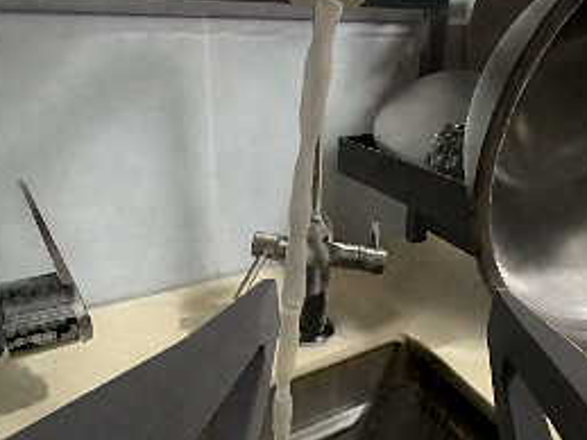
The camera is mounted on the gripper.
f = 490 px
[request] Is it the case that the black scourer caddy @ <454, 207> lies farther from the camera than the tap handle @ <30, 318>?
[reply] Yes.
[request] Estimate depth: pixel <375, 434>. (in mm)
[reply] The depth is 411 millimetres.
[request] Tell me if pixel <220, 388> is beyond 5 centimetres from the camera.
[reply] Yes.
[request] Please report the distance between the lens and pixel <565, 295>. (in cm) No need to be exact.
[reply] 18 centimetres or so.
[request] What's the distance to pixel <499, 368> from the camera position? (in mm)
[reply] Approximately 99 millimetres.
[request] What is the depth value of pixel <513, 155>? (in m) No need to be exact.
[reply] 0.19 metres.
